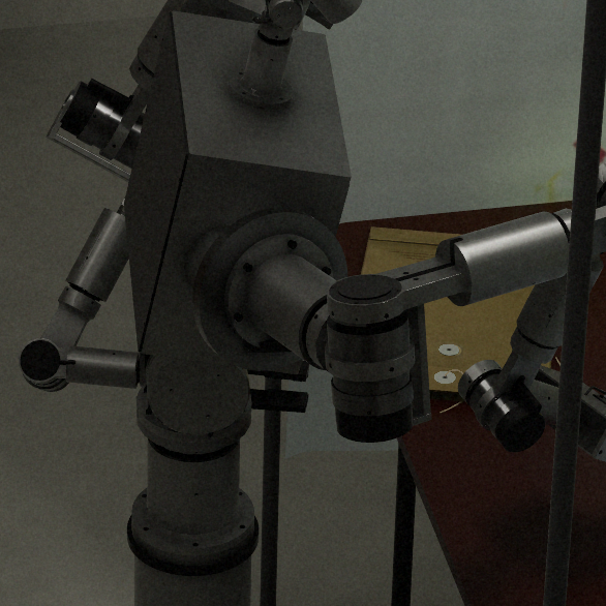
**Question:** Please report the distance between the lens and the spot at pixel (478, 440). (in m)
**Answer:** Approx. 4.56 m

**Question:** Please report the distance between the lens and the spot at pixel (402, 420). (in m)
**Answer:** Approx. 3.89 m

**Question:** Please report the distance between the lens and the spot at pixel (261, 452). (in m)
**Answer:** Approx. 5.80 m

**Question:** Please report the distance between the lens and the spot at pixel (293, 344). (in m)
**Answer:** Approx. 3.95 m

